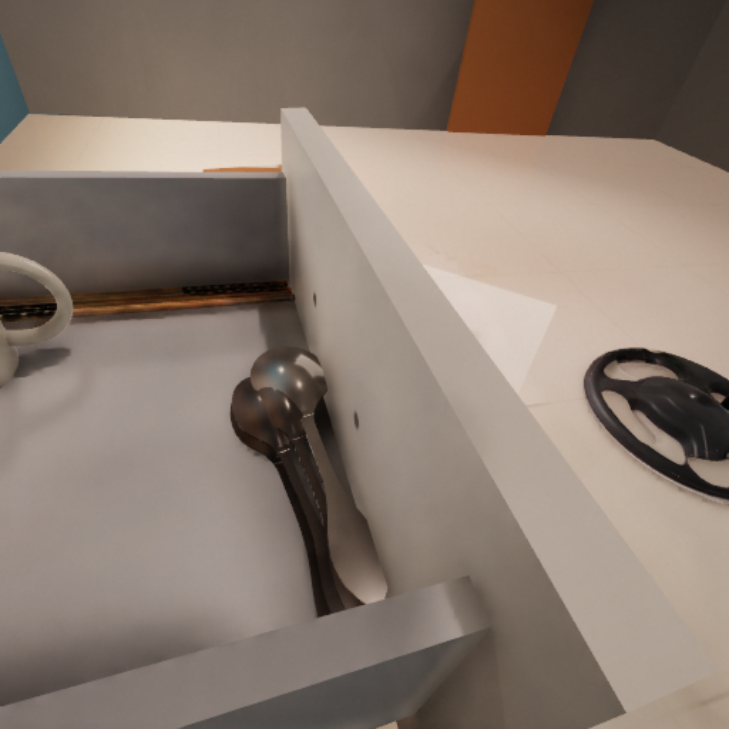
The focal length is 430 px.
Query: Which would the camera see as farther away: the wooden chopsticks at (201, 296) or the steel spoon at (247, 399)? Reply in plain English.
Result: The wooden chopsticks is farther.
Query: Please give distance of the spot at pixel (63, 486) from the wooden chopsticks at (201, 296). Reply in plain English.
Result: About 16.8 centimeters, straight-line.
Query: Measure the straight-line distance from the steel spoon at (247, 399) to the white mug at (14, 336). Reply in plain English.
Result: About 15.2 centimeters apart.
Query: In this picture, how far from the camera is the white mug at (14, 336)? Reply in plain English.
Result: The depth is 26.8 centimeters.
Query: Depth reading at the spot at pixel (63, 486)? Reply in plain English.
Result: About 21.7 centimeters.
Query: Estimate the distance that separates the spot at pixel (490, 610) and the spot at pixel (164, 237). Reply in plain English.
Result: Approximately 31.7 centimeters.
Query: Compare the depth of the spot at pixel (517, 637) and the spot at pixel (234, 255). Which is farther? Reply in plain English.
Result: My answer is the spot at pixel (234, 255).
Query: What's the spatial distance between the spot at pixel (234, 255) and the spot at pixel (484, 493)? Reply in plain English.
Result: Looks like 30.0 centimeters.
